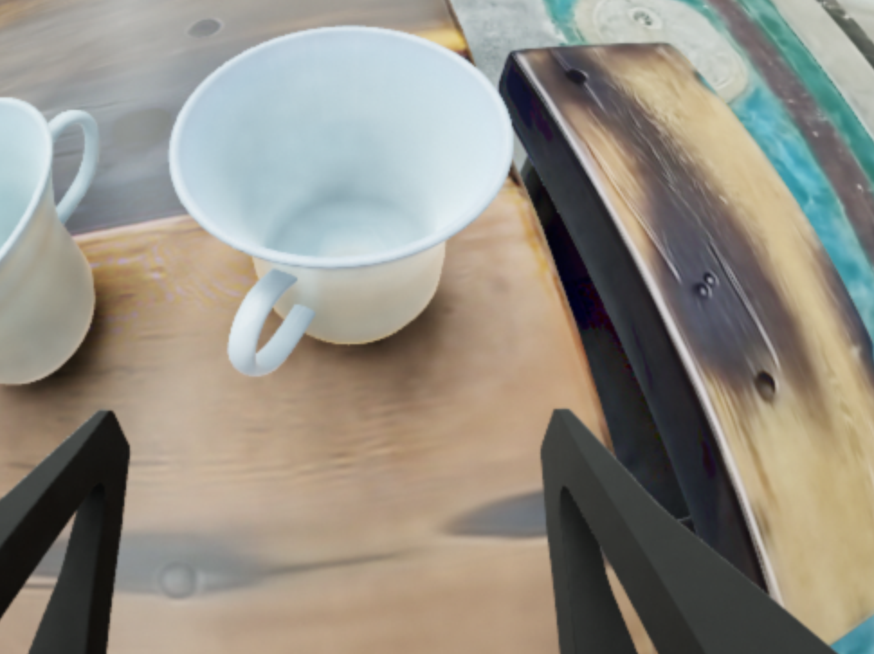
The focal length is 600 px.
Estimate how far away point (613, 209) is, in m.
0.604
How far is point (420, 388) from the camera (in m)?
0.191
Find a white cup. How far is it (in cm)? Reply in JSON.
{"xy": [357, 245], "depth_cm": 21.2}
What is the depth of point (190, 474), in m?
0.178
